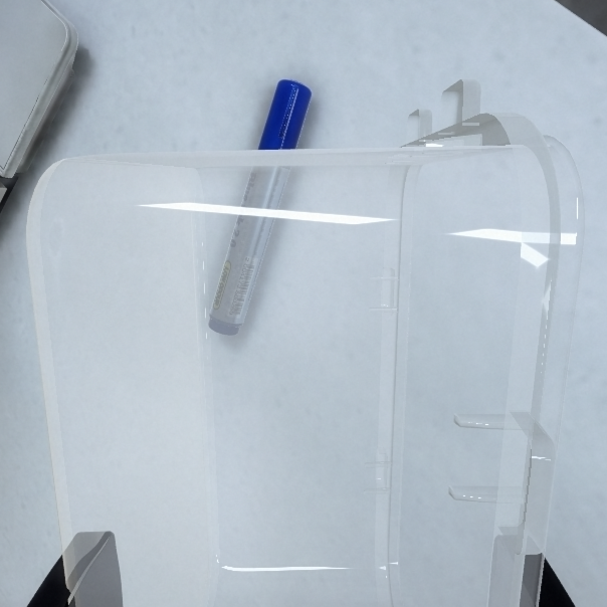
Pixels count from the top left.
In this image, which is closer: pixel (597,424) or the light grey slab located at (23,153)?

pixel (597,424)

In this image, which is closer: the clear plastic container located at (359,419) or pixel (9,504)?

the clear plastic container located at (359,419)

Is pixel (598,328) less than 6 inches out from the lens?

no

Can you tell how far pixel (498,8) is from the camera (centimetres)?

21.0 centimetres

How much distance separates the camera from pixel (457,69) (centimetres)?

21.9 centimetres

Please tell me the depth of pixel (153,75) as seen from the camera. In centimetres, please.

28.5 centimetres

